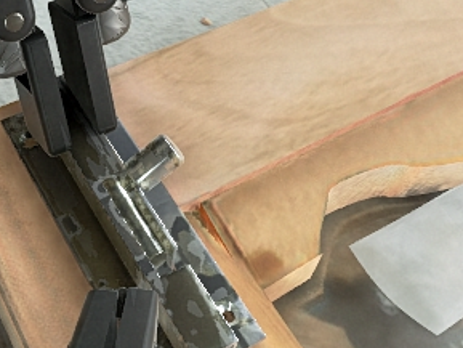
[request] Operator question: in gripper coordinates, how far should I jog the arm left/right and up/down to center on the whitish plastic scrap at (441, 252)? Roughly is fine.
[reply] right: 9 cm; down: 1 cm
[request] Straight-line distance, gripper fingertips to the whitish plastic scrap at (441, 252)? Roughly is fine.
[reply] approx. 12 cm
